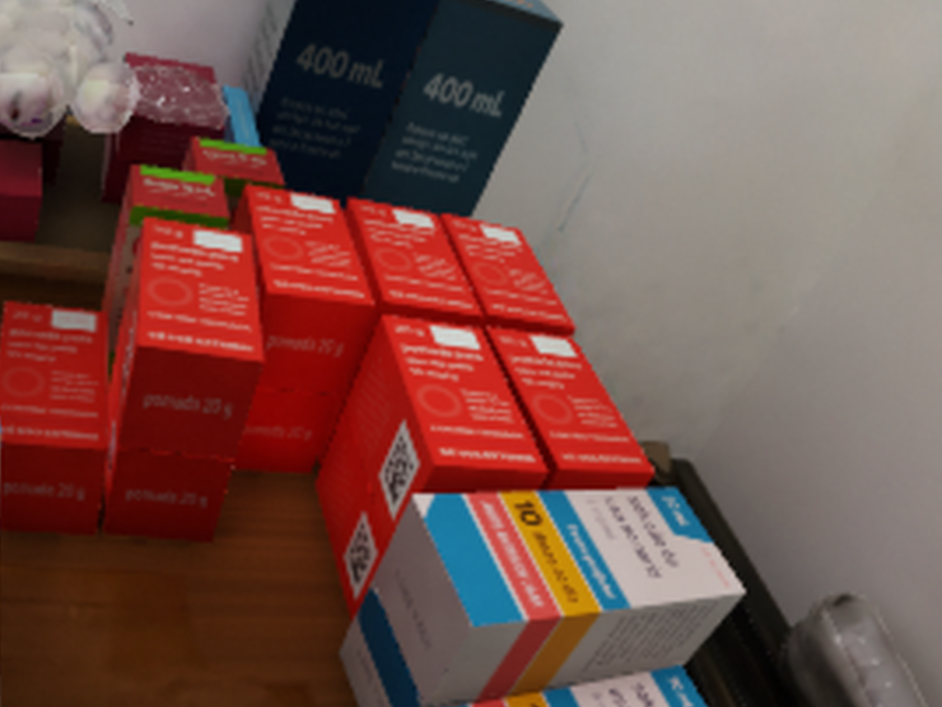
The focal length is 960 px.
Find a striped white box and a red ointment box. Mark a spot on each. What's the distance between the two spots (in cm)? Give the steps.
Striped white box: at (611, 565), depth ~ 30.6 cm
Red ointment box: at (173, 383), depth ~ 28.9 cm
Offset across the image ~ 15.1 cm
Depth offset = 30.6 - 28.9 = 1.7 cm
Total distance = sqrt(offset across the image**2 + depth offset**2) = sqrt(15.1**2 + 1.7**2) = 15.2 cm
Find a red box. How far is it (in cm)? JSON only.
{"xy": [50, 390], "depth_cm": 30.3}
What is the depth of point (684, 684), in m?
0.341
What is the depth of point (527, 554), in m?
0.292
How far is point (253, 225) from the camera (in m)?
0.352
